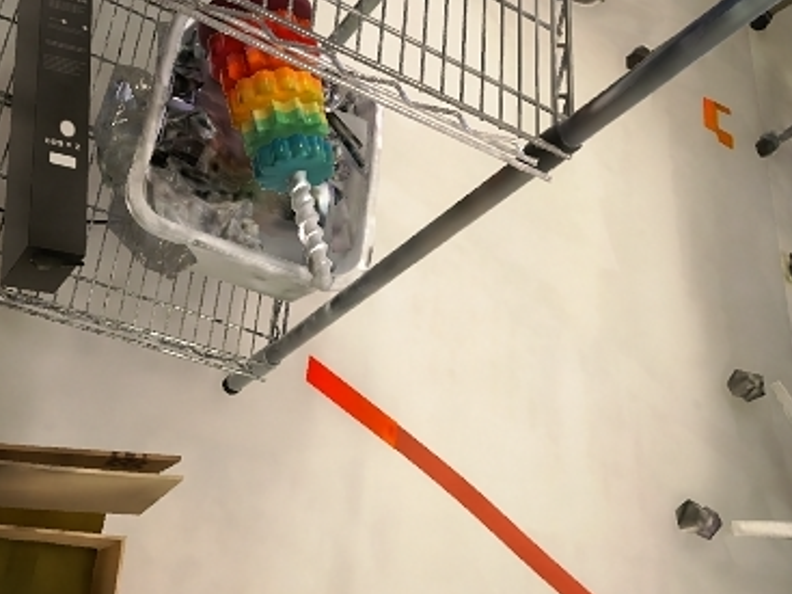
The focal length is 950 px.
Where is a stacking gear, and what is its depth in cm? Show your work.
Location: (281, 150)
Edge pixels: (252, 171), (332, 154)
Apparent span = sqrt((332 - 252)^2 + (171 - 154)^2) = 82 px
Physical span: about 10.0 cm
Distance = focal length * physical span / apparent span = 950 * 10.0 / 82 = 115.9 cm
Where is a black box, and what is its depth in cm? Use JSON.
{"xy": [37, 227], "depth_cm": 103.3}
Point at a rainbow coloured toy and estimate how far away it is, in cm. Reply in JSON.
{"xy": [303, 201], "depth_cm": 115.0}
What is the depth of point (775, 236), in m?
2.342
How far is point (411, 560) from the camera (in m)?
1.434
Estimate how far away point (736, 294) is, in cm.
215.8
